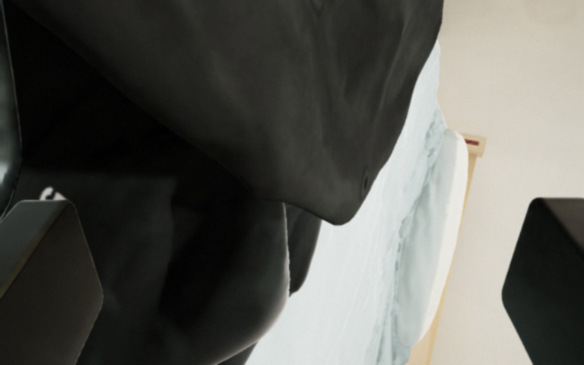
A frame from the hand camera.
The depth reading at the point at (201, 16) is 2.4 inches.
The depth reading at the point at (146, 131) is 5.8 inches.
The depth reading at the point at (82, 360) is 4.9 inches.
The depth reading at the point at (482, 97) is 73.2 inches.
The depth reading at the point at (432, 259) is 48.1 inches.
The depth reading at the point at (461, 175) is 49.3 inches.
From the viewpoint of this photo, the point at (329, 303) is 21.4 inches away.
